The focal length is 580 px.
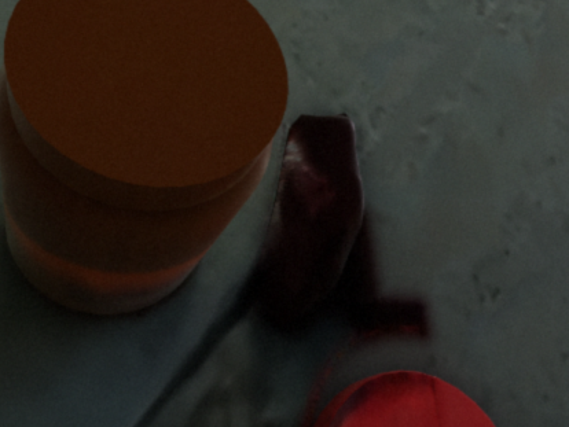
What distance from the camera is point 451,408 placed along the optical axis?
287mm

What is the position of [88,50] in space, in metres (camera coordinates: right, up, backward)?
(-0.056, 0.047, -0.160)

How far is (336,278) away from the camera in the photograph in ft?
1.006

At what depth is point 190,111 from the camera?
0.164 meters

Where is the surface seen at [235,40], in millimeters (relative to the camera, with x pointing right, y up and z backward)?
(-15, 55, -180)

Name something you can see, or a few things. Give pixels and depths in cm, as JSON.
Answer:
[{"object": "orange-brown jar", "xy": [113, 110], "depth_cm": 15.5}]

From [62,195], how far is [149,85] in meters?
0.041

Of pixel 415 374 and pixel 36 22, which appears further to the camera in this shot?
pixel 415 374

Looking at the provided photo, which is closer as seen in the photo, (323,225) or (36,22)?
(36,22)

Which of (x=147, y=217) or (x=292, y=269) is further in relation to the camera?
(x=292, y=269)

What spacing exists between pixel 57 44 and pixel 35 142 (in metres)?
0.029

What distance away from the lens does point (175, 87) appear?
0.166m

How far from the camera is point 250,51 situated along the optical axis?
18.1 centimetres

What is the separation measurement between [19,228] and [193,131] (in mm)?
86

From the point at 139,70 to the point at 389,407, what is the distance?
0.637 ft

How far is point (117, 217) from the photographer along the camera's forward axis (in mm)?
168

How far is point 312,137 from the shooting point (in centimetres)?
31.9

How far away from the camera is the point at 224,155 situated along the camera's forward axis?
163mm
